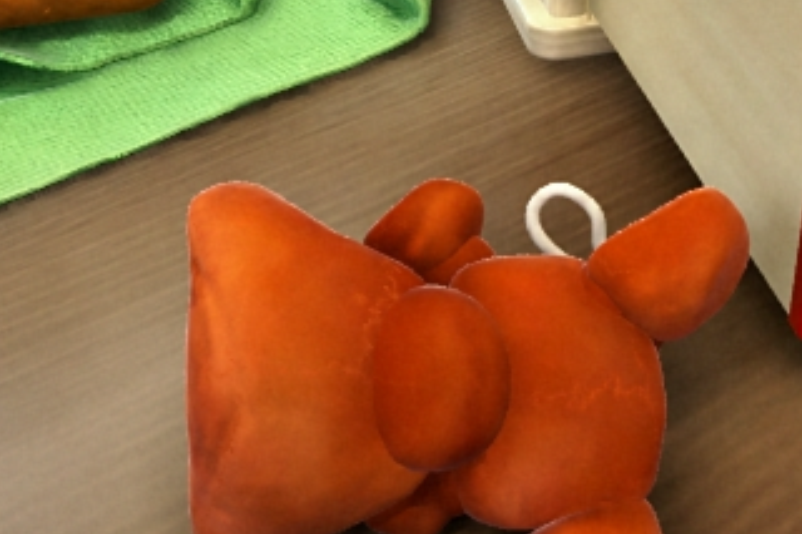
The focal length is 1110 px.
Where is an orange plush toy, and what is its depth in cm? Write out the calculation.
Pixel: (492, 384)
Opposite edges: (185, 409), (666, 427)
Span in the image = √((666 − 185)² + (427 − 409)²) = 481 px
Physical span ≈ 5.9 cm
Depth = focal length × physical span ÷ span in the image = 1110 × 5.9 ÷ 481 = 13.6 cm
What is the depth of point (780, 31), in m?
0.16
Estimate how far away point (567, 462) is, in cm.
13.5
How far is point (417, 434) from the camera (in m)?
0.13
